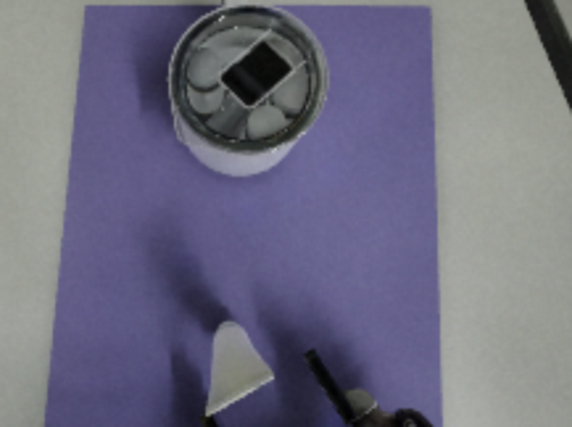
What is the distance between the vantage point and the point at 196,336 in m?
0.364

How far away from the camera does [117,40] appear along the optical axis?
0.364 meters

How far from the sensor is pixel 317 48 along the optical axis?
0.280 meters

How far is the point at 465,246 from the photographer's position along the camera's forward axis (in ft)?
1.301

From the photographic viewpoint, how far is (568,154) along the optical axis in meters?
0.410

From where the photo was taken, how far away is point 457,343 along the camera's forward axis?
392 mm

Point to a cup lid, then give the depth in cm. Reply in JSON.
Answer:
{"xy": [235, 54], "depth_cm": 28.4}

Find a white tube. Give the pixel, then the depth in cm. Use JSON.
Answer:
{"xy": [233, 372], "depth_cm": 24.8}

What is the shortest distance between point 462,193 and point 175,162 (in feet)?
0.657

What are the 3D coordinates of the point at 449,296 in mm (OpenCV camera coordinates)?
(99, 51, 393)

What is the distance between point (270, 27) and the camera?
0.289m

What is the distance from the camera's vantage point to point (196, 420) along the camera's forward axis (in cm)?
36.2

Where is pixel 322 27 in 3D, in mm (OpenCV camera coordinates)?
(23, -141, 387)
